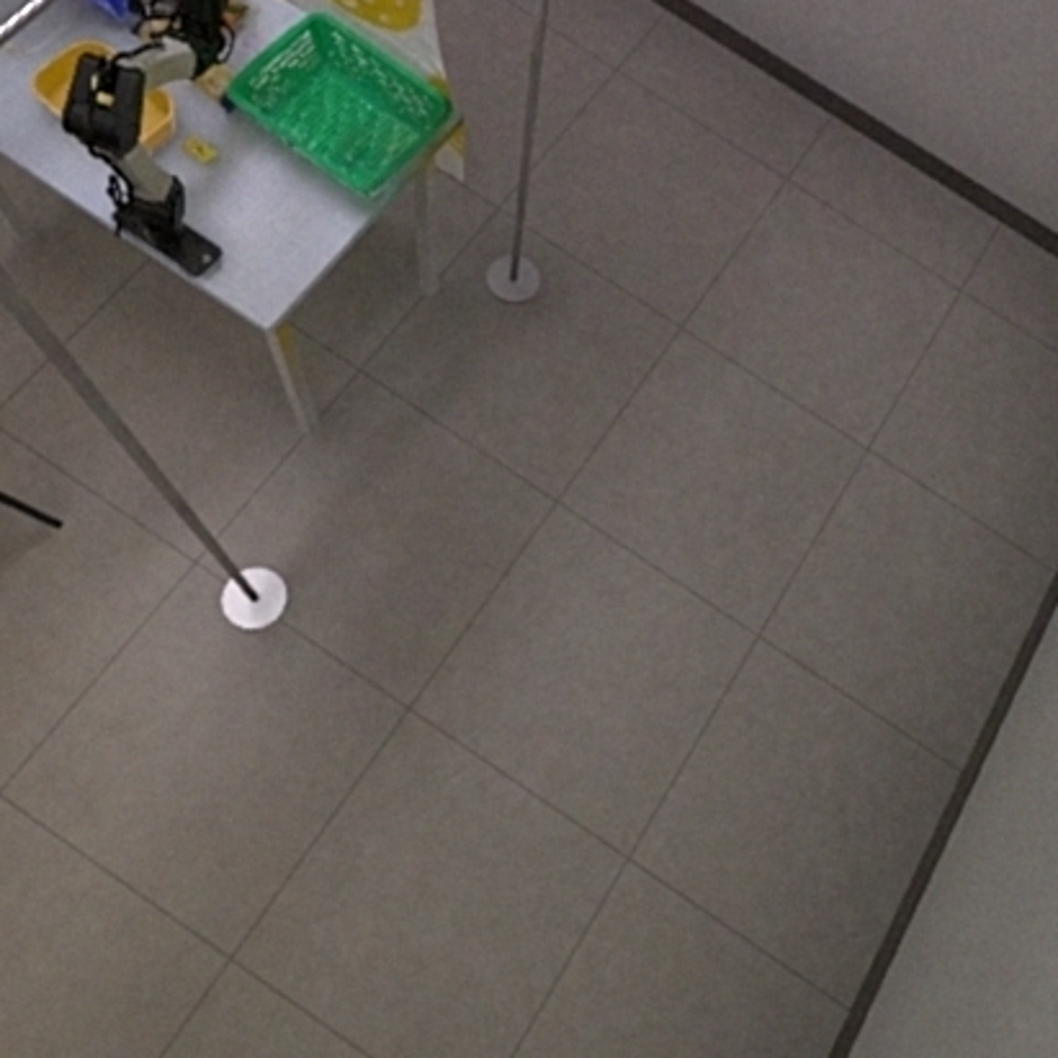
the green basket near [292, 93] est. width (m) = 0.36
